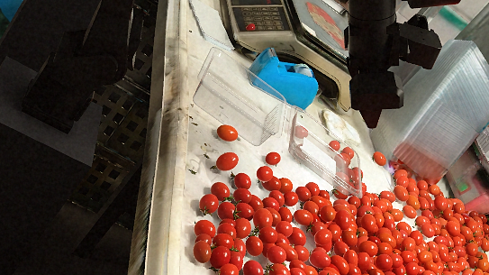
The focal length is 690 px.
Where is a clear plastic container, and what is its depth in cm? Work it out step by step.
Position in the image: (229, 81)
Opposite edges: (199, 71), (361, 187)
Size in the image = sqrt((361 - 199)^2 + (187 - 71)^2) = 199 px
True size ≈ 34.6 cm
Distance = focal length * true size / size in the image = 690 * 34.6 / 199 = 120.0 cm
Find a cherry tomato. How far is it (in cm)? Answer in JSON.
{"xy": [220, 191], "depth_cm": 96.0}
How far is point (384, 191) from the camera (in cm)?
135.5
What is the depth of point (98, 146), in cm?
191.8
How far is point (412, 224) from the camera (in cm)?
138.0
